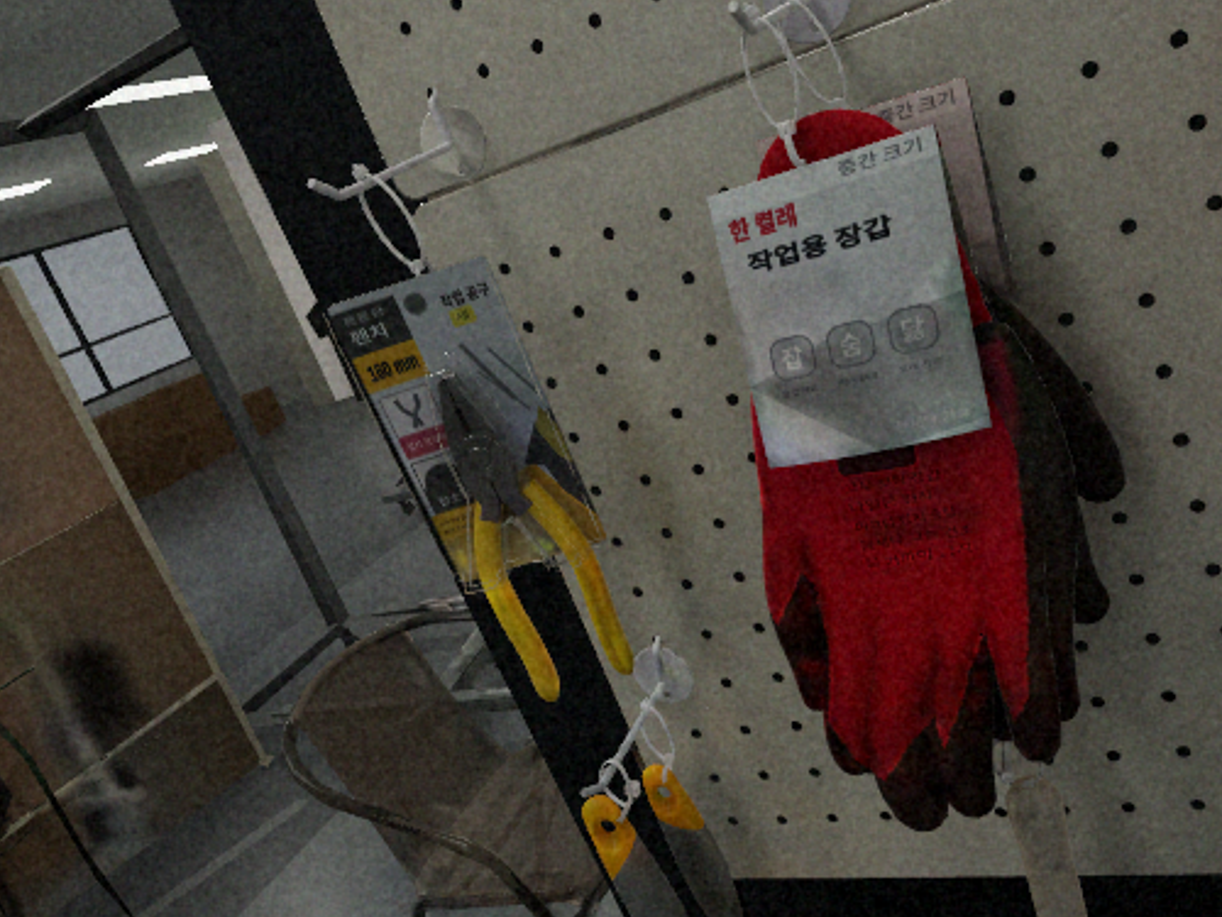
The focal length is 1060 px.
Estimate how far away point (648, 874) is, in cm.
50.1
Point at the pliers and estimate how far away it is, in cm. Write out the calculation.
Pixel: (499, 465)
Endpoints: (402, 464), (544, 393)
Span in the image = √((544 − 402)² + (464 − 393)²) = 159 px
Actual span ≈ 6.9 cm
Depth = focal length × actual span ÷ span in the image = 1060 × 6.9 ÷ 159 = 46.0 cm
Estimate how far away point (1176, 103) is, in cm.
36.9
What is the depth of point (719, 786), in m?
0.571
